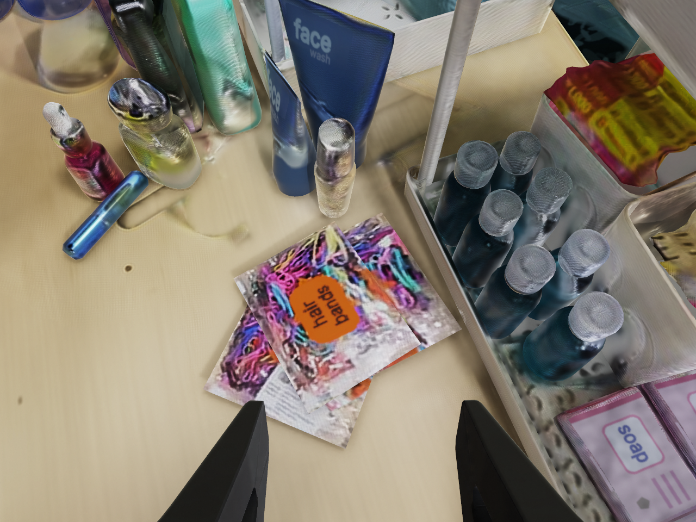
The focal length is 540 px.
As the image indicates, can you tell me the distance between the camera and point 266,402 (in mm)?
350

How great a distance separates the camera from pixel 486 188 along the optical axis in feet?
1.15

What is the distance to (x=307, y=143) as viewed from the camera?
1.219 ft

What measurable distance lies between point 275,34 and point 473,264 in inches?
8.56

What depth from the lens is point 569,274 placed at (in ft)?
1.04

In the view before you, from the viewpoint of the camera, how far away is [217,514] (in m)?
0.07

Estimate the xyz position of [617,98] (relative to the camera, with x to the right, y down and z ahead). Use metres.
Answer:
(0.148, -0.090, 0.299)

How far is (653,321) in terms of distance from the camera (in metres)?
0.30

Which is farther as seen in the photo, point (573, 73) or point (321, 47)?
point (321, 47)

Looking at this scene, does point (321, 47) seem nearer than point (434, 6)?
Yes

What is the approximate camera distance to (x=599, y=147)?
307mm

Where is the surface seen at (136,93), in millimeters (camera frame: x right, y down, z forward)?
(-139, -110, 356)

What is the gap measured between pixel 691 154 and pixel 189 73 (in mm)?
366

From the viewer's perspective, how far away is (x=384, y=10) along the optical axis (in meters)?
0.50

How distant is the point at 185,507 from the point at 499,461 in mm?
45

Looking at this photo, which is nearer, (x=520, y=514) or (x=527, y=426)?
(x=520, y=514)

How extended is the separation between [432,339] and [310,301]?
0.09 metres
